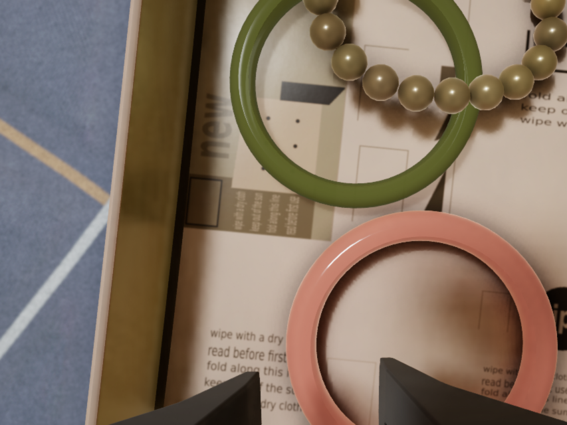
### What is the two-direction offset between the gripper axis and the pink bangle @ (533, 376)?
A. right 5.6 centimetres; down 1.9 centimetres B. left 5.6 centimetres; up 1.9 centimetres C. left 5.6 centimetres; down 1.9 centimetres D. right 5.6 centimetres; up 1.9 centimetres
A.

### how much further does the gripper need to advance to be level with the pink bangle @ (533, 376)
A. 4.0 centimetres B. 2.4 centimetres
A.

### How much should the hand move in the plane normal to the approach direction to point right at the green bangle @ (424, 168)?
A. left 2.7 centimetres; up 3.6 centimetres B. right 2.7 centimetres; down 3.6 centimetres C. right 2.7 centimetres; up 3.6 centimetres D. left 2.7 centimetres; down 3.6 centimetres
C.

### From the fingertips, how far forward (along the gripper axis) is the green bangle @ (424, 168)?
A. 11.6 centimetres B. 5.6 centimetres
B.

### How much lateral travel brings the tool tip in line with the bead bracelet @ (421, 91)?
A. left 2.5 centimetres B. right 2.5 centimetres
B.

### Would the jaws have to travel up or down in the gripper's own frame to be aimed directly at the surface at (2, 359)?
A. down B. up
A.

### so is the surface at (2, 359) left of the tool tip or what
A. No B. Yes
B.

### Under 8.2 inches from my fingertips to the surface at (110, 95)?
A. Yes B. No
A.

